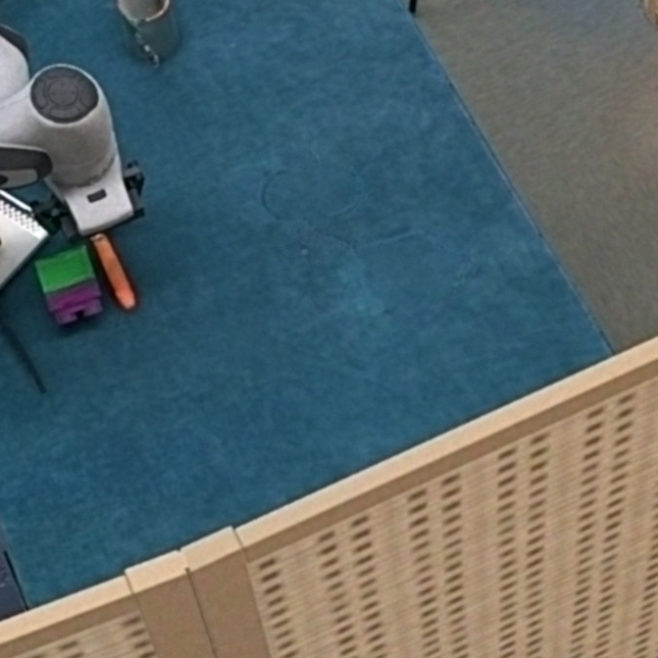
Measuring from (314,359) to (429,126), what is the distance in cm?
35.2

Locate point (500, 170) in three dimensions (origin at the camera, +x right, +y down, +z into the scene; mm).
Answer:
(207, -192, 2510)

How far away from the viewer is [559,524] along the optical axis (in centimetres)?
142.7

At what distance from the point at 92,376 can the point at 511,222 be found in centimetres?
52.7

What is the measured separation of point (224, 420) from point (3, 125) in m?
0.432

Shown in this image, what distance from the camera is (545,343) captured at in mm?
2383

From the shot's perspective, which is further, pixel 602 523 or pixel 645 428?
pixel 602 523

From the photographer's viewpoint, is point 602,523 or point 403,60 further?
point 403,60

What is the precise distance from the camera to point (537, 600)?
1527 millimetres

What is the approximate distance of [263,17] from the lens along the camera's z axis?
2.655 meters

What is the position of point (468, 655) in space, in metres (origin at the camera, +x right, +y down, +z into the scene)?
(0.103, 0.242, 1.554)

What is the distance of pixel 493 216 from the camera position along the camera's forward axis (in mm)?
2476

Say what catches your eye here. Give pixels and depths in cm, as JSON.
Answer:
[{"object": "metal cup", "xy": [157, 30], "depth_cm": 258.4}, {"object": "purple toy block", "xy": [76, 297], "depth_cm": 239.4}]

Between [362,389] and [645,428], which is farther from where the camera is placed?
[362,389]

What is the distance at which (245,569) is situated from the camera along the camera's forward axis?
4.054 feet

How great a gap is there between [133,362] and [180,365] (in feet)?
0.182

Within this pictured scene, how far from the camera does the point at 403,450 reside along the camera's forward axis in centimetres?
232.6

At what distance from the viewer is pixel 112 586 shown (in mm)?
1205
